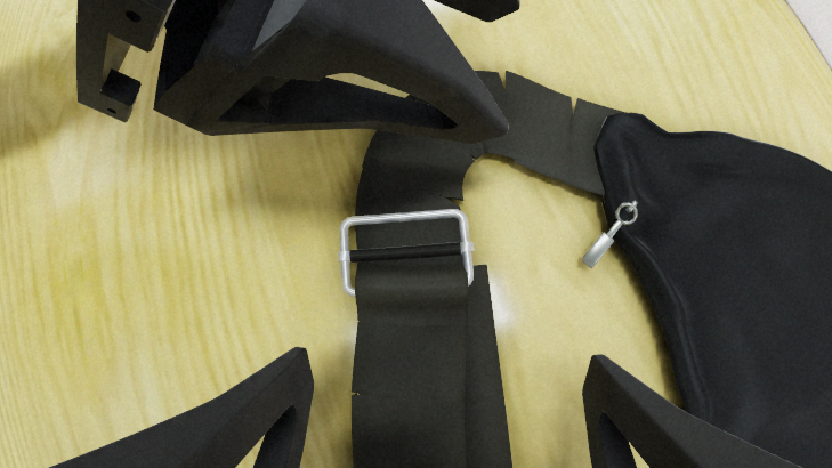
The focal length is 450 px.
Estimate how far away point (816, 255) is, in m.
0.155
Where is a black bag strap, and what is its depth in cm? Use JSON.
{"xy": [414, 385], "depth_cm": 13.6}
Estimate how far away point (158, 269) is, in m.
0.149
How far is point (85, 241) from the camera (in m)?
0.149
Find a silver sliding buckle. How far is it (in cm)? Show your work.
Position in the image: (461, 247)
Opposite edges: (337, 257), (473, 245)
Size in the image = sqrt((473 - 337)^2 + (257 - 245)^2) = 137 px
Actual size ≈ 4.6 cm
Distance from the camera = focal length * actual size / size in the image = 450 * 4.6 / 137 = 15.1 cm
